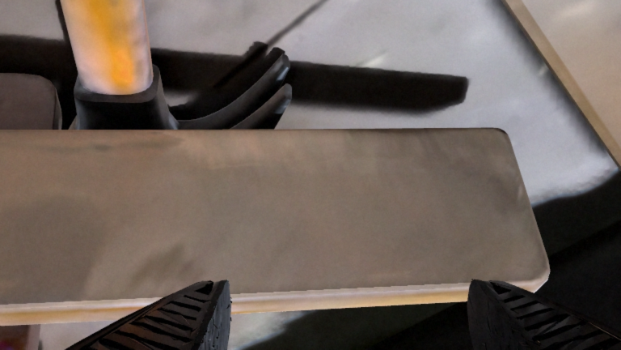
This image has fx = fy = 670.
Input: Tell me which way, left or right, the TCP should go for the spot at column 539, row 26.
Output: right
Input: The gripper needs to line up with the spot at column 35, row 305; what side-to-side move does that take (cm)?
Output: 8.3 centimeters left
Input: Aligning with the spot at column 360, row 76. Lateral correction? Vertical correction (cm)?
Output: 1.2 centimeters right, 0.1 centimeters up
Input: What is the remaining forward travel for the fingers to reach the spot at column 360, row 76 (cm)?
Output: 13.9 centimeters
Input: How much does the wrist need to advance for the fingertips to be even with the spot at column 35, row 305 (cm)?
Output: 4.0 centimeters
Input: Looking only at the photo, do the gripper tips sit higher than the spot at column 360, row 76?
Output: no
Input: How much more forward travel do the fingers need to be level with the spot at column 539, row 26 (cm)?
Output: 0.9 centimeters
